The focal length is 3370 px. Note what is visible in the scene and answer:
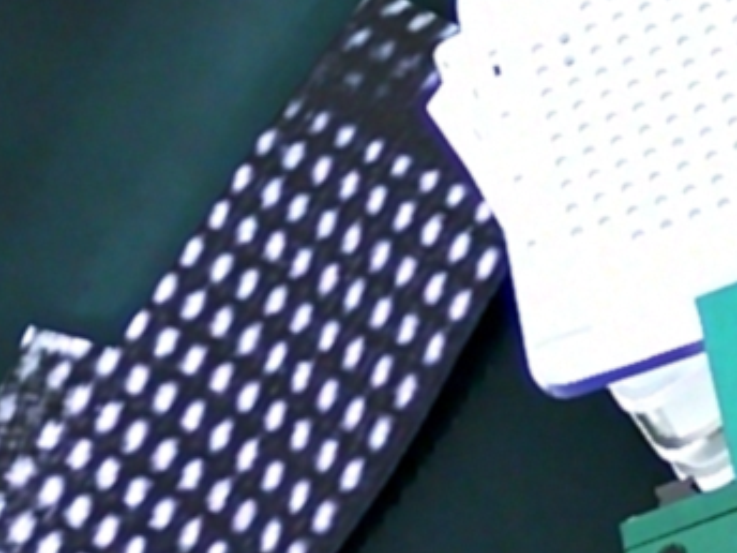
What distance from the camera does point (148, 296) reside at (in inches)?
39.00

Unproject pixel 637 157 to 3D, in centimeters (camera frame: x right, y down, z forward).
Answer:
(5.7, -2.5, 71.7)

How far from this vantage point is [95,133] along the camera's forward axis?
3.396 feet

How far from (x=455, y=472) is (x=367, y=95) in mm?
131

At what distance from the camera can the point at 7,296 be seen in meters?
1.015

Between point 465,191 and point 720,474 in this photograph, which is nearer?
point 720,474

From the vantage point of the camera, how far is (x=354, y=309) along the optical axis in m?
0.939

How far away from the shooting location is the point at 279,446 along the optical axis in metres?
0.930

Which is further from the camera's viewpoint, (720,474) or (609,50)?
(720,474)

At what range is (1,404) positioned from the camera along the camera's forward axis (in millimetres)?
991

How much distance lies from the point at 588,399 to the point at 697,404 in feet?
0.242

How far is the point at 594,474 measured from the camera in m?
0.889

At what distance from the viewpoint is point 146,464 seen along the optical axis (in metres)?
0.951

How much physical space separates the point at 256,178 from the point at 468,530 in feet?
0.476

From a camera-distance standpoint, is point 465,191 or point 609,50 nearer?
point 609,50

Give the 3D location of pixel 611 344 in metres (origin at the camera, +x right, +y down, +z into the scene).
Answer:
(0.050, 0.014, 0.695)

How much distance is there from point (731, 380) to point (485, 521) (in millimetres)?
238

